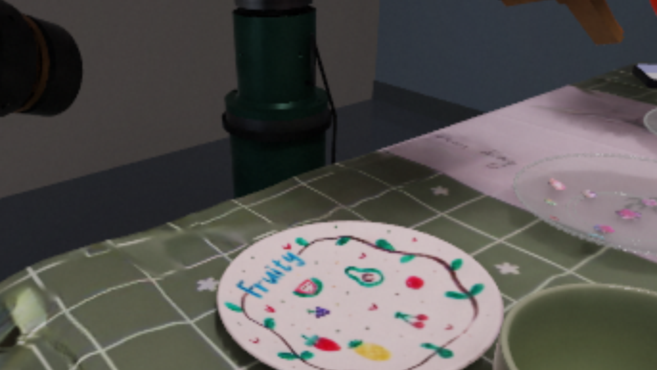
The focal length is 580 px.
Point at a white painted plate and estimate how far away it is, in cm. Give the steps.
Location: (372, 282)
Edge pixels: (216, 304), (503, 304)
Size in pixels = 503 - 216 = 287 px
True size: about 14.1 cm
Depth = focal length * true size / size in pixels = 580 * 14.1 / 287 = 28.5 cm
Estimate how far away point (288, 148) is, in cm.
72.3
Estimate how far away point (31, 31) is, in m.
0.36
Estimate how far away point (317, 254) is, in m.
0.34
